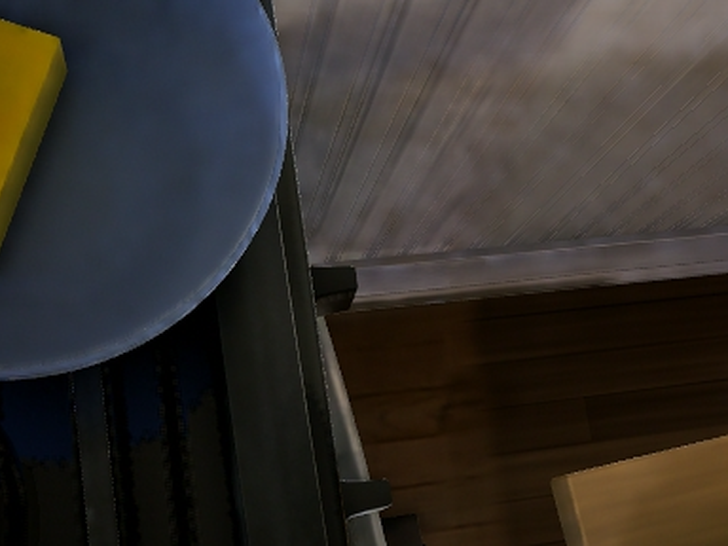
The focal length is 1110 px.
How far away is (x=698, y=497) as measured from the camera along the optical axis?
476 mm

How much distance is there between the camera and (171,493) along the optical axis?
42.4 cm

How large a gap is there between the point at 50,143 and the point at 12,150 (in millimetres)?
32

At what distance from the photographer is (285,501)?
387 mm

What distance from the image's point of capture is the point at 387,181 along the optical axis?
985 mm

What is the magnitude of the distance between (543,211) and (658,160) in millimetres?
155

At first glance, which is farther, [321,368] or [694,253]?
[694,253]

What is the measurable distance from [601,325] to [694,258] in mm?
150

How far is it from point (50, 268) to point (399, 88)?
0.435m

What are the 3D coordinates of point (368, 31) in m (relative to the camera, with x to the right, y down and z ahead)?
(0.003, -0.151, 0.692)

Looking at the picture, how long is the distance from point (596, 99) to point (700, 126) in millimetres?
146

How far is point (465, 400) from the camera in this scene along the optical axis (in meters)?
1.378

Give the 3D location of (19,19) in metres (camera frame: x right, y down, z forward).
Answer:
(-0.125, -0.092, 0.409)

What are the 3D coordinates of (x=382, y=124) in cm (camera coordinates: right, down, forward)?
(1.4, -11.4, 84.9)

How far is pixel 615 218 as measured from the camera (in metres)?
1.222

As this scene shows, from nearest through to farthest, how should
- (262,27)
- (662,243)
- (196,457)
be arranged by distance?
(262,27) < (196,457) < (662,243)

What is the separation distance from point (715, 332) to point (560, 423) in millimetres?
254

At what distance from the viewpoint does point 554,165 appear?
3.307 feet

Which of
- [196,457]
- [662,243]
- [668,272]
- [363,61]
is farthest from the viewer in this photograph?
[668,272]

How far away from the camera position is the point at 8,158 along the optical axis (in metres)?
0.372

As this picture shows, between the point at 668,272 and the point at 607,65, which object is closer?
the point at 607,65

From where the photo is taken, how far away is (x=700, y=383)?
1.432 m

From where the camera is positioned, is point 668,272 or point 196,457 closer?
point 196,457
